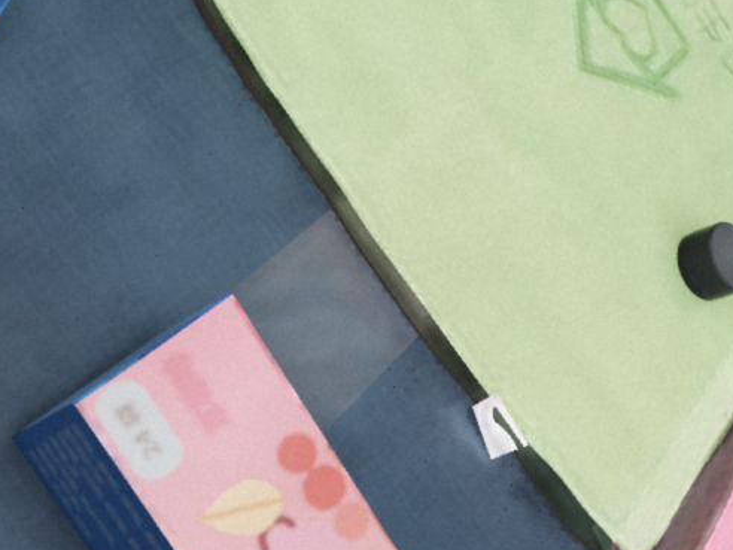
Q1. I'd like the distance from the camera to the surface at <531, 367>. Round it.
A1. Estimated at 0.42 m.

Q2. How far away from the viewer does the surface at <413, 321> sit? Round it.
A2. Depth: 0.39 m.

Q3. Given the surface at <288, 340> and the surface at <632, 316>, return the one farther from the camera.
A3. The surface at <632, 316>, I'd say.

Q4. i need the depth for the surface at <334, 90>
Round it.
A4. Around 0.40 m.

